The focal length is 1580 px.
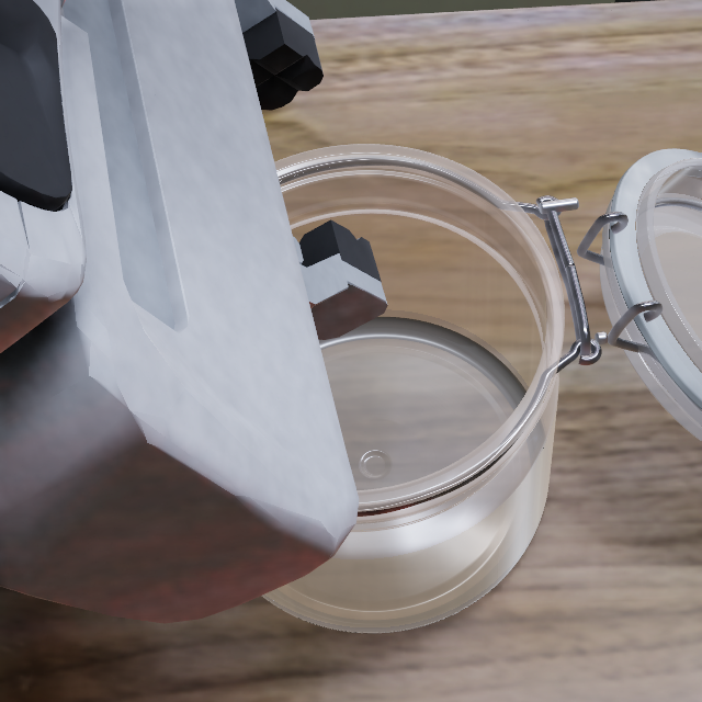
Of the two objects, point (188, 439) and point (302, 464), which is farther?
point (302, 464)

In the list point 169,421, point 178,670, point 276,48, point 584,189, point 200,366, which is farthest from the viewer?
point 584,189

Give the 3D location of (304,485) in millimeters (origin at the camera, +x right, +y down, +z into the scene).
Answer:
(-7, 20, 231)

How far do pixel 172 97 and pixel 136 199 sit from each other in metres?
0.026

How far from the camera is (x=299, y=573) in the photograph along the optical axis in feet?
0.797

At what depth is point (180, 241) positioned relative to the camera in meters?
0.237

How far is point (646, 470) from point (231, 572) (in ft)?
0.505

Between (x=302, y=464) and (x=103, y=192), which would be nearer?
(x=103, y=192)

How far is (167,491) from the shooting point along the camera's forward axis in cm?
21.3

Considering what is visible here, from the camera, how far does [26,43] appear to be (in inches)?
7.64

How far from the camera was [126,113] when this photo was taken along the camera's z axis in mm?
245

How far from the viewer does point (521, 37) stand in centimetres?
42.9

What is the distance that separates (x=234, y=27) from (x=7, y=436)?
10.9 centimetres

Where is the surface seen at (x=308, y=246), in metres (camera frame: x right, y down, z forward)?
(-0.008, -0.020, 0.309)

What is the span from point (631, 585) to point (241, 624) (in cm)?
8.7

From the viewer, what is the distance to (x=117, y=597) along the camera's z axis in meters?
0.237

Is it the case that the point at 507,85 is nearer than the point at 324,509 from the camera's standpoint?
No

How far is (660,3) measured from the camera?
430 millimetres

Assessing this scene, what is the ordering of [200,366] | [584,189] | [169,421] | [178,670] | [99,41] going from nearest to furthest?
[169,421], [200,366], [99,41], [178,670], [584,189]

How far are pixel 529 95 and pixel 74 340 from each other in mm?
247

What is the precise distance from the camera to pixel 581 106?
41.6 cm

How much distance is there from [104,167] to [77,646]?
17.5cm

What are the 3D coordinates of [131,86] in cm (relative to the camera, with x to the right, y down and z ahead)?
(-3.4, -4.2, 24.8)
